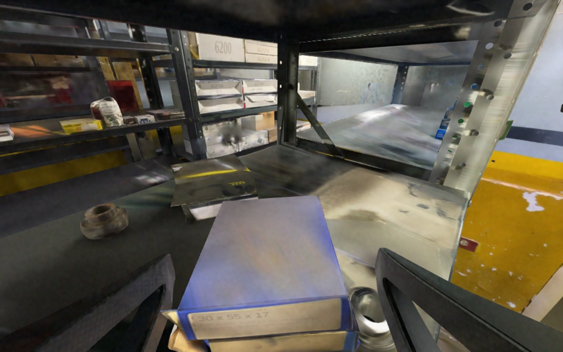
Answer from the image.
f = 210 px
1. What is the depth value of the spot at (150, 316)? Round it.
0.08 m
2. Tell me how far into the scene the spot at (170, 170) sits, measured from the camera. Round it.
1.05 m
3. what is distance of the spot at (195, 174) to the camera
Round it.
0.29 m
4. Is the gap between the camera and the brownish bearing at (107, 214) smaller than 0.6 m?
yes
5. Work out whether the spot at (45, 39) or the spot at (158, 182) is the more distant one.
the spot at (158, 182)
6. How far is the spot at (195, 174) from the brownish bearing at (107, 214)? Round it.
0.11 m
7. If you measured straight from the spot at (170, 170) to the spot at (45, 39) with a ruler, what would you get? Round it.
0.60 m
